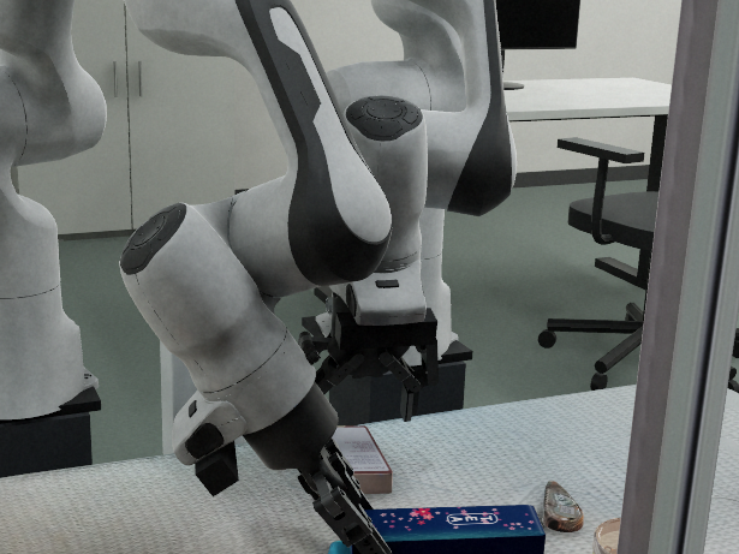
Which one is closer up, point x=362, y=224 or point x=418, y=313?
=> Should be point x=362, y=224.
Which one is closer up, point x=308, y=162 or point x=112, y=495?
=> Should be point x=308, y=162.
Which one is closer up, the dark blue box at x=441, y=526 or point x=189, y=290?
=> Should be point x=189, y=290.
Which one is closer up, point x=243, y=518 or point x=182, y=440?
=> Should be point x=182, y=440.
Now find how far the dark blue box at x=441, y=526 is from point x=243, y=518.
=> I'd say 20.4 centimetres.
